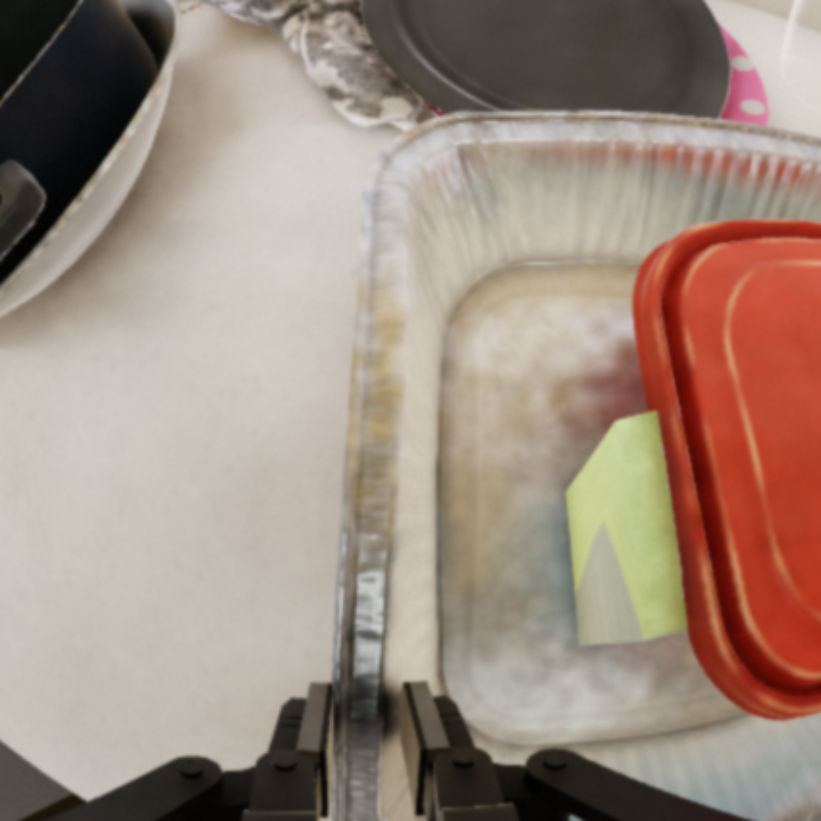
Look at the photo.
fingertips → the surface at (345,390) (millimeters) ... 128
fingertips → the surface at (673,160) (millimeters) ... 212
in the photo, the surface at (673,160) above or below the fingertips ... above
